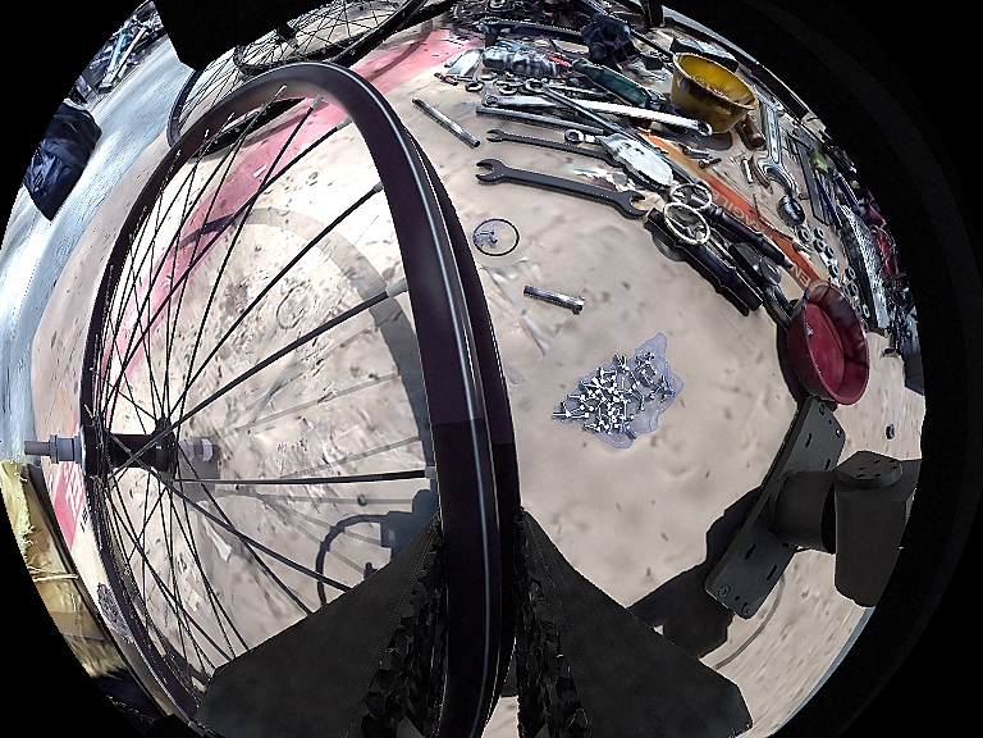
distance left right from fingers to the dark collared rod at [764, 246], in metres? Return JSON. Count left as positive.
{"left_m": -0.267}
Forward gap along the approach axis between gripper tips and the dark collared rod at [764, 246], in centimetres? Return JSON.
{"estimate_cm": 20.5}
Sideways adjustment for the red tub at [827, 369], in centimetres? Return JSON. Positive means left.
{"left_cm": -34.3}
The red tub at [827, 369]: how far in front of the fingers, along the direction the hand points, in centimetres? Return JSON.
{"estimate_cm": 15.2}
